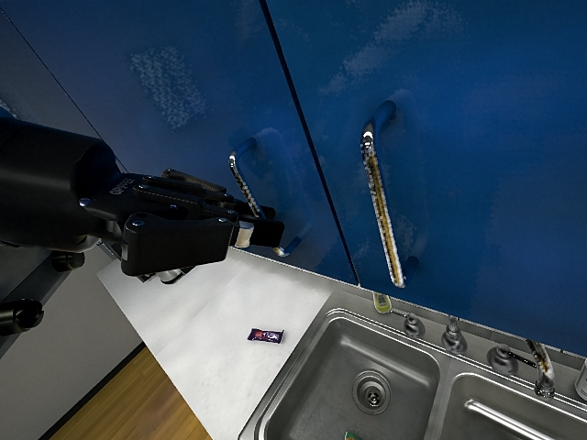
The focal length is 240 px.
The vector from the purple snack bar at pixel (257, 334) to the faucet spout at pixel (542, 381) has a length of 76 cm.
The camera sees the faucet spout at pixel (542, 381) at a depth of 37 cm.
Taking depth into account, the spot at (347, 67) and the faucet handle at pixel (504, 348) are 74 cm apart.
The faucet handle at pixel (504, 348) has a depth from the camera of 56 cm.
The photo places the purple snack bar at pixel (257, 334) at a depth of 91 cm.
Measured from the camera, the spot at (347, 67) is 12 cm away.
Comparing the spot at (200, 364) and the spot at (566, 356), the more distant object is the spot at (200, 364).
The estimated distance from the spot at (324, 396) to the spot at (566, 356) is 63 cm.
